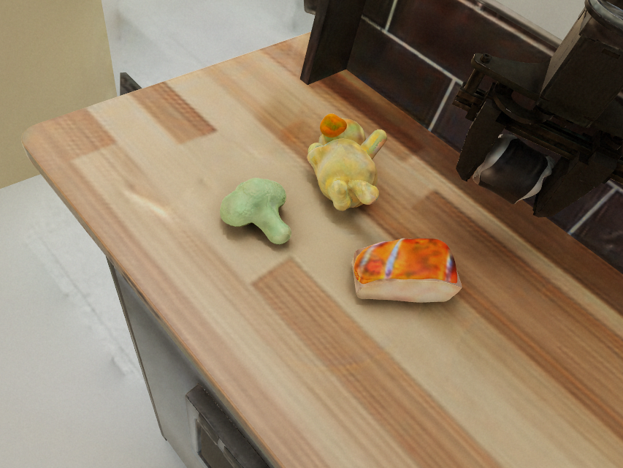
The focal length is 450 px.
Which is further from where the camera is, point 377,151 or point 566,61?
point 377,151

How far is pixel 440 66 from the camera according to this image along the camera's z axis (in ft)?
1.050

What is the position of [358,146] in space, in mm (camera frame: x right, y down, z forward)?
(29, -54, 275)

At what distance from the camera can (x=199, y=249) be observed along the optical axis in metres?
0.248

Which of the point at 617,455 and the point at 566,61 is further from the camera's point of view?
the point at 617,455

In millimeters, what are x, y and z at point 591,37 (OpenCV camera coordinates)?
(119, -83, 188)

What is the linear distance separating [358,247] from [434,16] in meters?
0.170

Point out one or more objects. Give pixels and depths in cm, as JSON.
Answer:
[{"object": "yellow plush toy", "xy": [347, 164], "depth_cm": 26.5}, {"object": "green broccoli", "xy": [262, 207], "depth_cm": 24.8}]

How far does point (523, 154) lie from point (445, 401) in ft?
0.453

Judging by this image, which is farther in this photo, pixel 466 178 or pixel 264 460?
pixel 264 460

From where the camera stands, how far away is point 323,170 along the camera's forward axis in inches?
10.62

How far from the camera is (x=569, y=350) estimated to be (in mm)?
252

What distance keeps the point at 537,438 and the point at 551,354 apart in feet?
0.166

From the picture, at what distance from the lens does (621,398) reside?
0.239m

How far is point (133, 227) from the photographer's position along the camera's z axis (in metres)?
0.249

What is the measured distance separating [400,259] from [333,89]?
0.185 metres

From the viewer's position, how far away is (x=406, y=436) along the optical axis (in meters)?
0.207

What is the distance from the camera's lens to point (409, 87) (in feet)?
1.140
